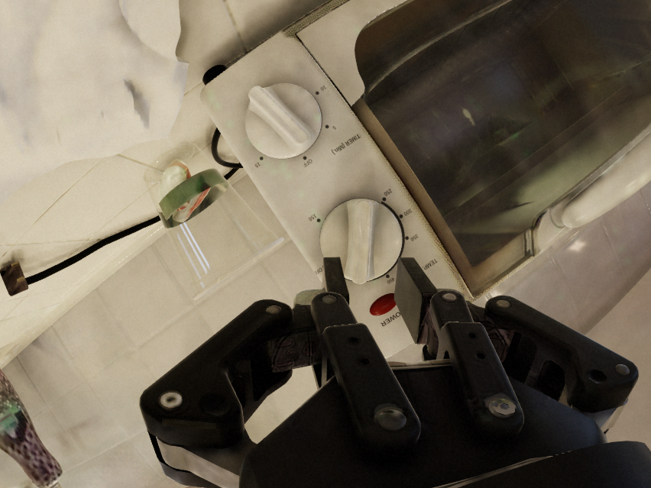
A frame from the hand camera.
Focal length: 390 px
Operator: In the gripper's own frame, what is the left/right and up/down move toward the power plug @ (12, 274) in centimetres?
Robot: Left 26.3 centimetres / down 3.8 centimetres.
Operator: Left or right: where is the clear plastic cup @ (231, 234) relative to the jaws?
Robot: Left.
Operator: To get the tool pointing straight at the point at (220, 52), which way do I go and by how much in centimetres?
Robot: Left 7.7 centimetres / up 10.6 centimetres.
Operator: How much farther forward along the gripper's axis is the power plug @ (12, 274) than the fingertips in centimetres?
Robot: 7.6 centimetres.
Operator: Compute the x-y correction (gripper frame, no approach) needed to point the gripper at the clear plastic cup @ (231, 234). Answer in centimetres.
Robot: Left 8.1 centimetres / down 2.1 centimetres.
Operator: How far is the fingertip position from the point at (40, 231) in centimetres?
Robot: 25.1 centimetres.
